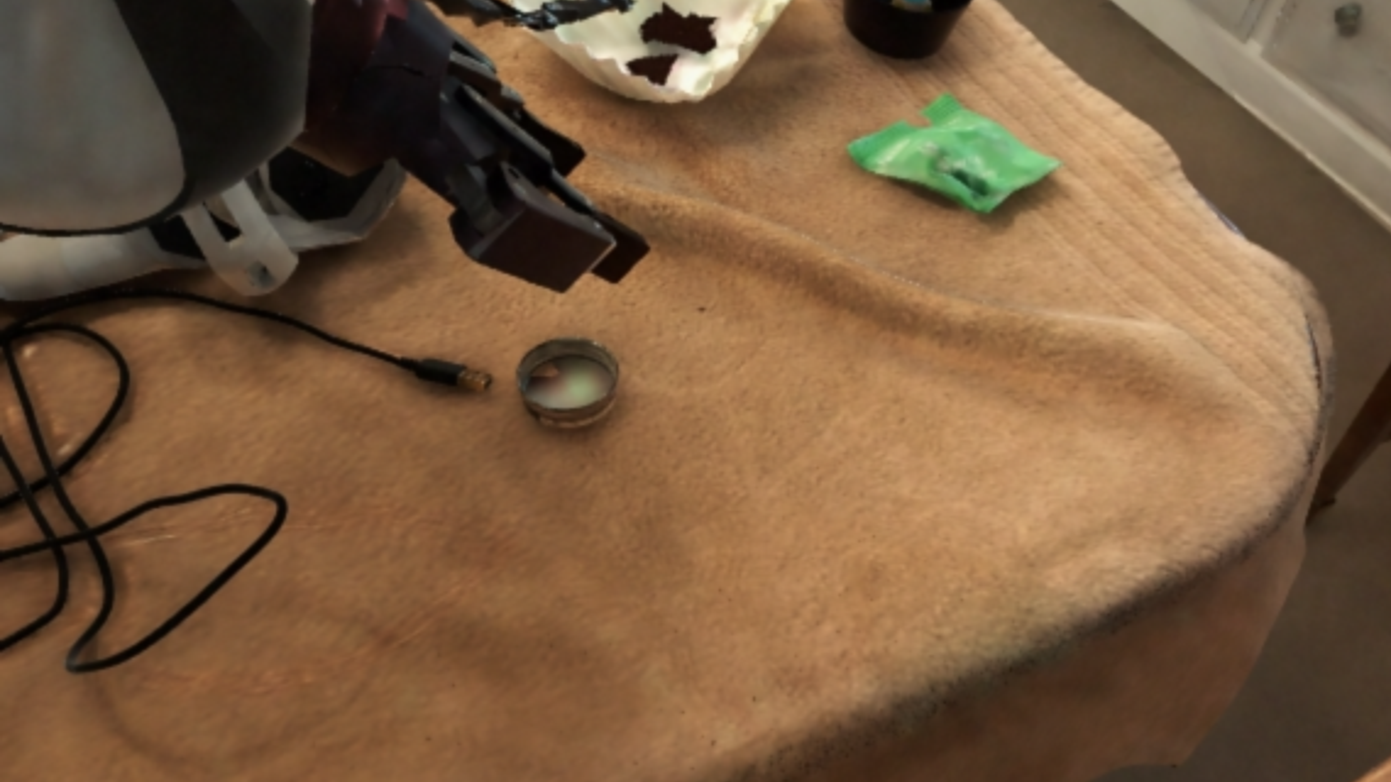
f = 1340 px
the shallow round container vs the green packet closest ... the shallow round container
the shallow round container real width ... 4.5 centimetres
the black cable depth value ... 58.6 centimetres
